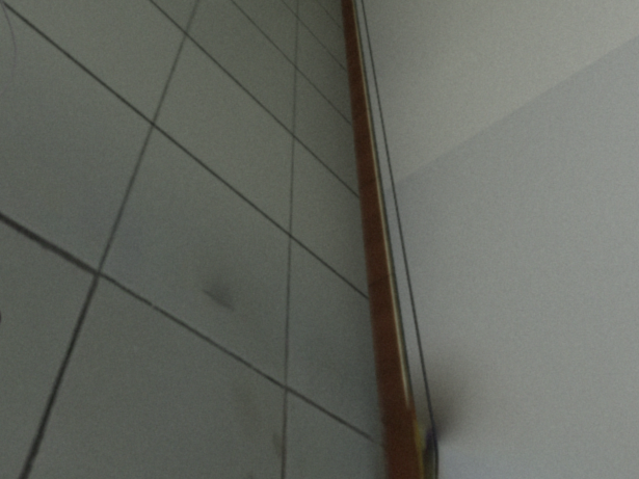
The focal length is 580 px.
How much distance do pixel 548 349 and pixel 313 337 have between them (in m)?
0.343

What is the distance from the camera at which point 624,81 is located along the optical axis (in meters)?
1.010

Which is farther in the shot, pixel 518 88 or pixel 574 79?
pixel 518 88

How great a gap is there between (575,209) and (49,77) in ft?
2.620

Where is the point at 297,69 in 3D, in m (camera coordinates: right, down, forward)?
(-0.054, -0.433, 1.437)

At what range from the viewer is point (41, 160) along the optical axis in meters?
0.642

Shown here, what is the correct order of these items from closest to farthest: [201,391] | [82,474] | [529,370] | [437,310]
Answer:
[82,474] → [201,391] → [529,370] → [437,310]

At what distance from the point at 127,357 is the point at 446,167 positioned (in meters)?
0.805

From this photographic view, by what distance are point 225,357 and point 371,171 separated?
749 millimetres

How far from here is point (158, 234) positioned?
73.9cm

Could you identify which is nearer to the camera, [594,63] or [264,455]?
[264,455]

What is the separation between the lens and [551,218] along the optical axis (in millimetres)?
955

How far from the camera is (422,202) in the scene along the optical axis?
3.935ft

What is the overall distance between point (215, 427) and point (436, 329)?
1.485ft

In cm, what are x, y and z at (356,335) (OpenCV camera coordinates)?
(6.6, 16.4, 102.6)

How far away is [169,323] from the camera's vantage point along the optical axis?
685mm

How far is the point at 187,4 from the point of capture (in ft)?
3.660

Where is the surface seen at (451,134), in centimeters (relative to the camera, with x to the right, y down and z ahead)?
(29.2, -23.3, 126.2)

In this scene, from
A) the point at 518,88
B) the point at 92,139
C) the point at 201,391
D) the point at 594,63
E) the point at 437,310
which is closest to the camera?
the point at 201,391

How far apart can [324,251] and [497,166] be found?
37.3 centimetres

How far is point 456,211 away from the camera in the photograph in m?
1.115

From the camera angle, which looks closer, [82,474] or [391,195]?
[82,474]

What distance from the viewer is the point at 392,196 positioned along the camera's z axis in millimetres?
1278
